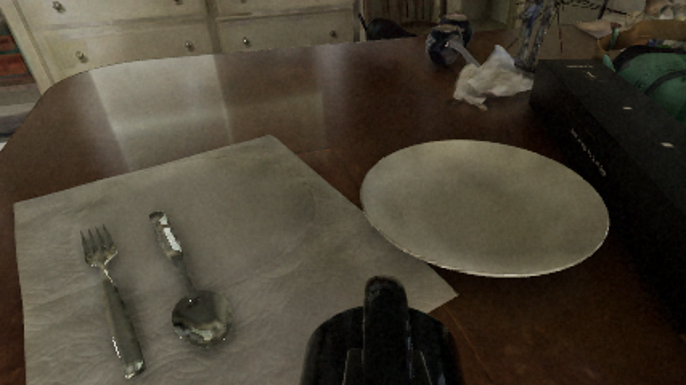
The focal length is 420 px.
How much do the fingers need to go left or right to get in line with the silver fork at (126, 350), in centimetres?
The lateral offset of the silver fork at (126, 350) from the gripper fingertips is 17.0 cm to the left.

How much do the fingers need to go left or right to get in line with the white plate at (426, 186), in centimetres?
The lateral offset of the white plate at (426, 186) from the gripper fingertips is 5.3 cm to the right.

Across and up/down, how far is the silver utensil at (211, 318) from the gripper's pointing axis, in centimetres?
To line the gripper up with the silver utensil at (211, 318) in its own frame, it should move 12.2 cm to the left and 3.0 cm down.

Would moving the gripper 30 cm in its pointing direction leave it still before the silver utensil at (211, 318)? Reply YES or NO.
NO

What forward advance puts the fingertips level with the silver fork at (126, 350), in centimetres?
The axial distance from the jaws to the silver fork at (126, 350) is 12.6 cm.

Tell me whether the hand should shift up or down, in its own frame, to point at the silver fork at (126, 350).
For pointing at the silver fork at (126, 350), the required vertical shift in the tool frame is down.

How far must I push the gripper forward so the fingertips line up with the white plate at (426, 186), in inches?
The forward distance from the fingertips along the approach axis to the white plate at (426, 186) is 11.7 in.

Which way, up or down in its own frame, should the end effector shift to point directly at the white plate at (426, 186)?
To aim directly at the white plate at (426, 186), the end effector must shift, in its own frame, up.

